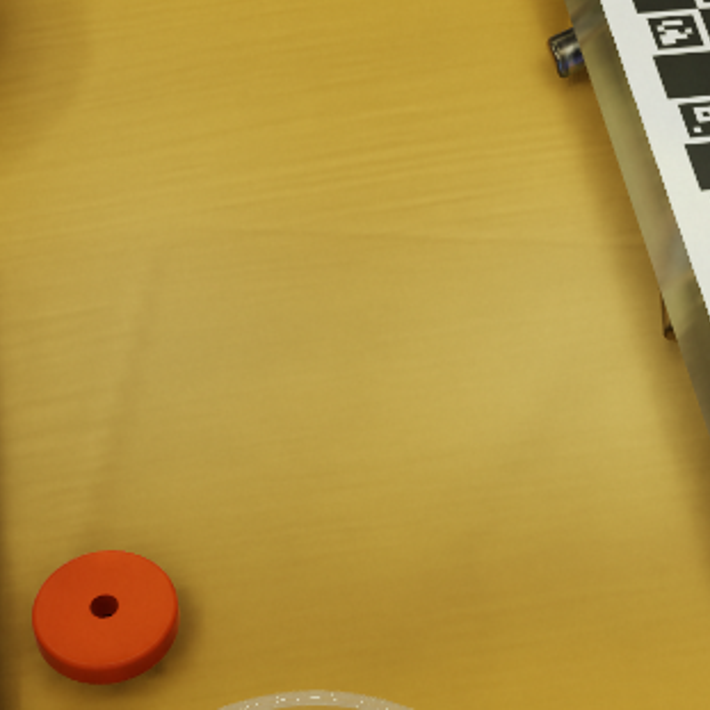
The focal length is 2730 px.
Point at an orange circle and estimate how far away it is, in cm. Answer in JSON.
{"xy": [110, 658], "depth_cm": 70.1}
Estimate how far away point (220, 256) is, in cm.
81.4
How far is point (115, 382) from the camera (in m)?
0.779
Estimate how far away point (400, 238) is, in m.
0.820
